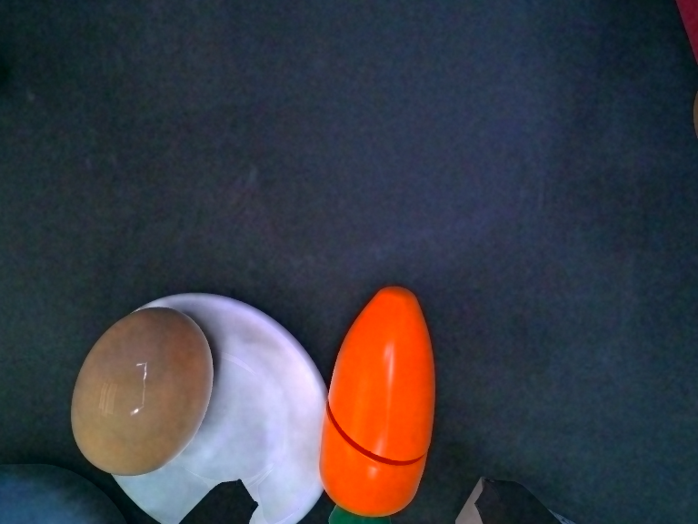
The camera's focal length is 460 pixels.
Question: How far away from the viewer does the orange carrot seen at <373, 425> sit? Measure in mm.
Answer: ~132mm.

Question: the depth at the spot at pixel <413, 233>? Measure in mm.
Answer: ~155mm.

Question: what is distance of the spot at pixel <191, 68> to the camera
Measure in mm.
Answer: ~161mm.

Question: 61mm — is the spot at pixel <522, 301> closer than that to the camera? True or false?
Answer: False.

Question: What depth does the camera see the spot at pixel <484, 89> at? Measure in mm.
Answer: ~143mm.

